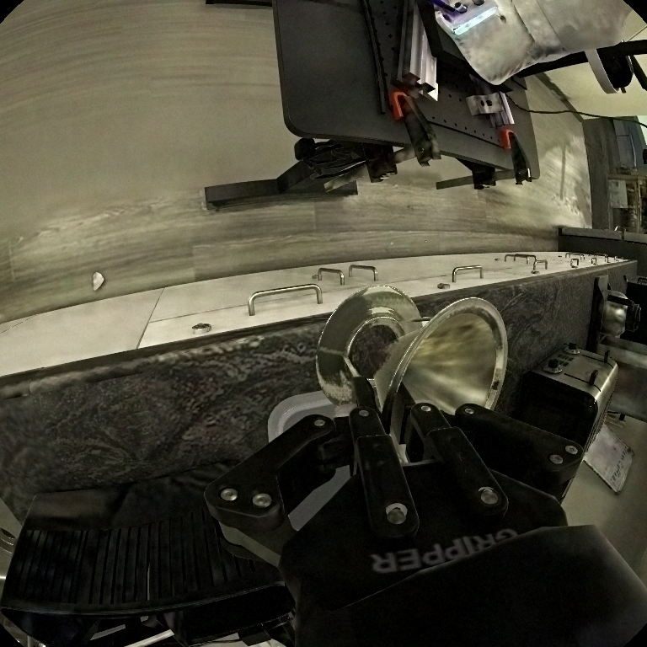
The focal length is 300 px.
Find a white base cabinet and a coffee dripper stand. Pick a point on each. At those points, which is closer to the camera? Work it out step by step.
White base cabinet: pixel (210, 300), depth ≈ 54.1 cm
Coffee dripper stand: pixel (352, 317), depth ≈ 20.9 cm
Depths: 20.9 < 54.1
Answer: coffee dripper stand
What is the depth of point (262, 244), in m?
1.113
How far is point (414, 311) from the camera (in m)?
0.235
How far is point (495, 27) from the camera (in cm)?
20.6
